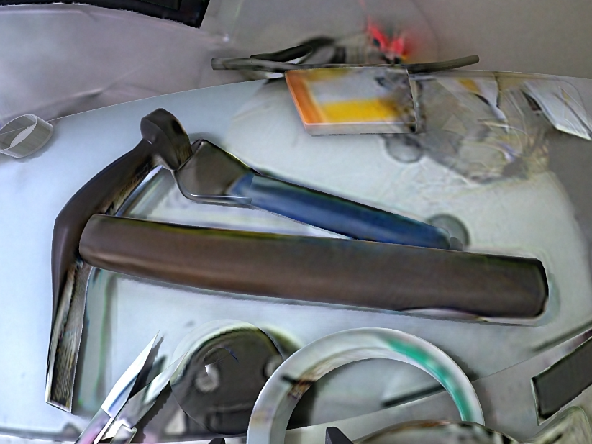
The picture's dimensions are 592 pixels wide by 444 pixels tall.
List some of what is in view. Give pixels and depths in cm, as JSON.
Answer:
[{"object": "pink thread snips", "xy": [107, 419], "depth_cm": 11.6}, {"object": "dark grey flat strip", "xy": [557, 393], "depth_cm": 12.2}, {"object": "orange yellow box", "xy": [323, 109], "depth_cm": 22.2}, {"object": "hammer", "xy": [401, 268], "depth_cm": 14.2}]

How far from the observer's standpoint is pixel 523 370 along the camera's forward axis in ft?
0.436

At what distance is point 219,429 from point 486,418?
107 mm

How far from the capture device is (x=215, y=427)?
121mm

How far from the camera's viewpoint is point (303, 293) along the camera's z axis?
5.65 inches

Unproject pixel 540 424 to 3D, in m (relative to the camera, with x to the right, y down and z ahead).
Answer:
(0.106, 0.086, 0.117)

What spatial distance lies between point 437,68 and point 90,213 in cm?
27.4

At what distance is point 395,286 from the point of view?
0.458ft

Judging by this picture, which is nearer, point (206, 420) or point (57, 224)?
point (206, 420)

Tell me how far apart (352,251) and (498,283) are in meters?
0.065

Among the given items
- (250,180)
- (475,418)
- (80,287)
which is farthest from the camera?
(250,180)

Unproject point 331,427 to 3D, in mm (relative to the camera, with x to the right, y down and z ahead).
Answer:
(10, 57, 92)

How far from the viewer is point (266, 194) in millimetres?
179

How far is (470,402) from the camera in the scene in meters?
0.116

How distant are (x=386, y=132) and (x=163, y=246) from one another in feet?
0.498

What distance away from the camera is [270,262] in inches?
5.64

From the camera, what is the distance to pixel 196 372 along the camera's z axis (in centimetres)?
13.4

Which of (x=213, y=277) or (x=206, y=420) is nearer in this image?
(x=206, y=420)
